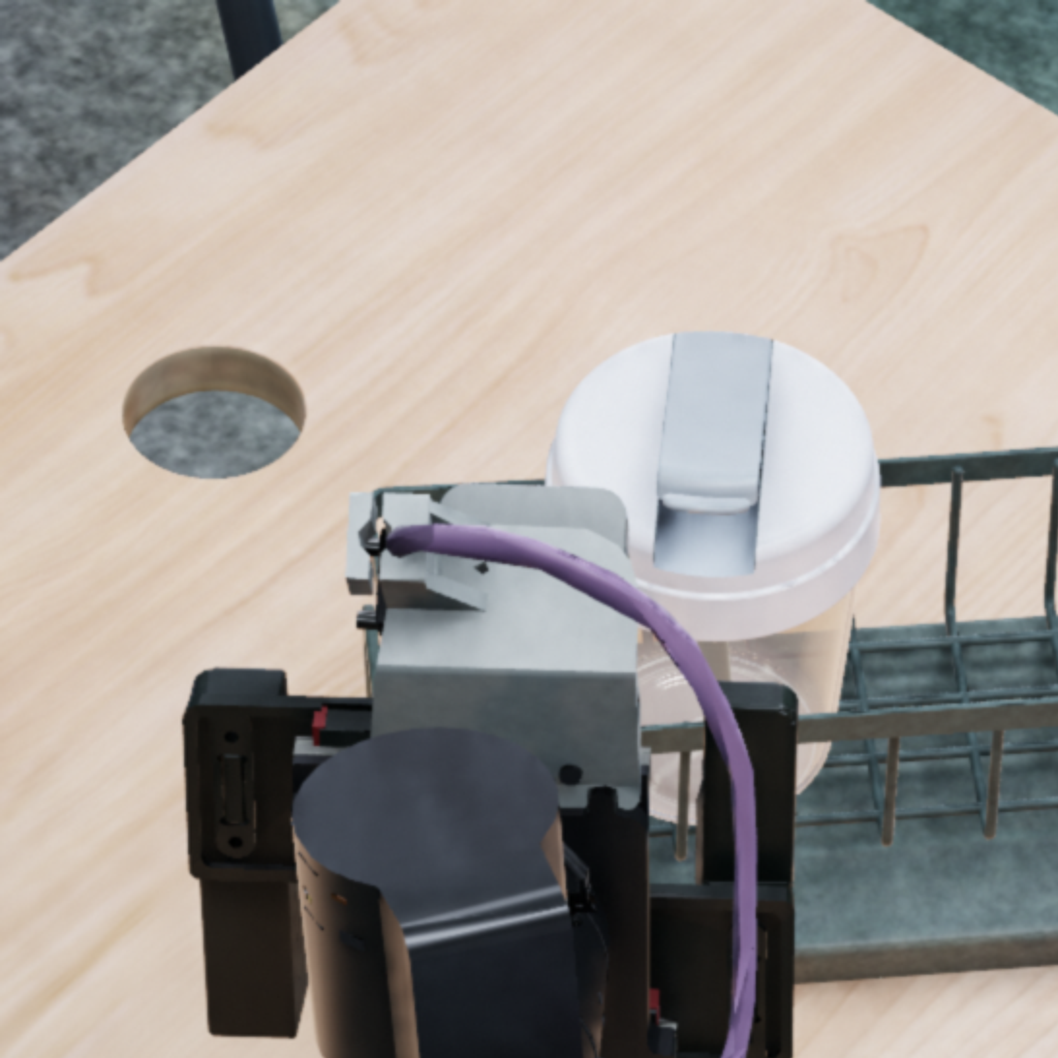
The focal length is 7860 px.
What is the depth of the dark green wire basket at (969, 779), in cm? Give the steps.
Physical span: about 13.6 cm
Edge pixels: (1014, 449), (1050, 964)
Span in pixels = sqrt((1050 - 1014)^2 + (964 - 449)^2) = 516 px
Depth = focal length * physical span / span in pixels = 7860 * 13.6 / 516 = 207.2 cm
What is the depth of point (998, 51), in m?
3.171
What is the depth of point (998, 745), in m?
2.005
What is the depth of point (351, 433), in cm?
218.3
